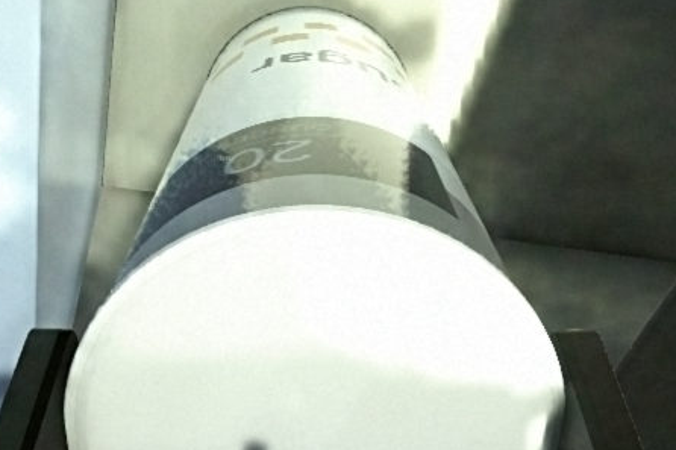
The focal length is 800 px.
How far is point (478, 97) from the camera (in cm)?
30.4
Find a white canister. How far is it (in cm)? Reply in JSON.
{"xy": [394, 426], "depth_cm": 11.9}
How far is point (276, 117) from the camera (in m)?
0.151
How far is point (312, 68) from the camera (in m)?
0.185
